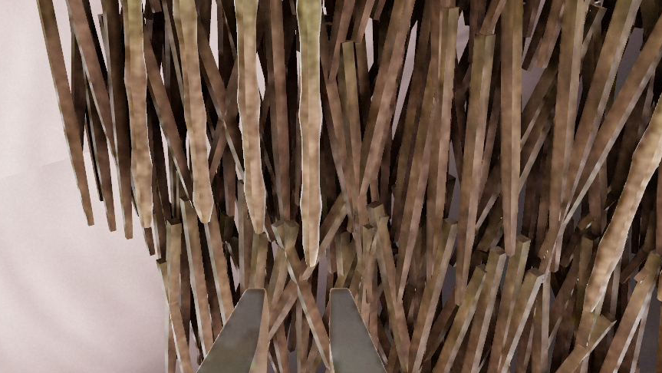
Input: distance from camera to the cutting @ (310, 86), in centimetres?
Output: 15.5 centimetres
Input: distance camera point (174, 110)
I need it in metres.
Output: 0.181 metres
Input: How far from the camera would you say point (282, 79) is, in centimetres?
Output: 16.4 centimetres
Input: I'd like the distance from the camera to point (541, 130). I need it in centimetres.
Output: 15.9 centimetres
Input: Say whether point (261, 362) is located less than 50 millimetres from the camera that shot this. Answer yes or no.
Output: No
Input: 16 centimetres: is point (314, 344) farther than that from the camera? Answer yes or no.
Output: Yes
